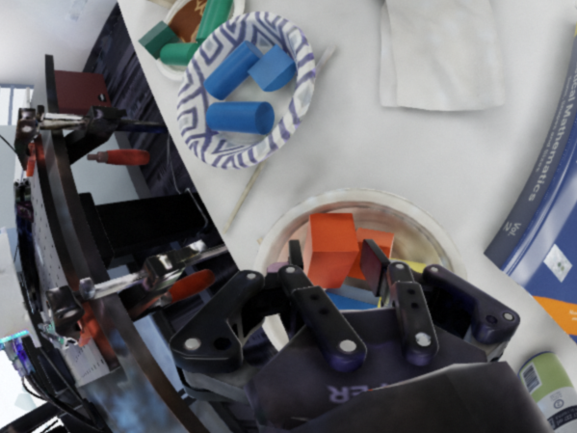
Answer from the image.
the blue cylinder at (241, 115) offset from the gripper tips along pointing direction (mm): 70
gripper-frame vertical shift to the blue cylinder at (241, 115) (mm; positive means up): 90
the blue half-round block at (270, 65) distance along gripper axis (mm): 77
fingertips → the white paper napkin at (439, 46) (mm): 175
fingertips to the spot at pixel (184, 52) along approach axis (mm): 123
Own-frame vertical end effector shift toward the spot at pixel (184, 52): up
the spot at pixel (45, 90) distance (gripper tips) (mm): 383
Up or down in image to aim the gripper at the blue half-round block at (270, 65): up
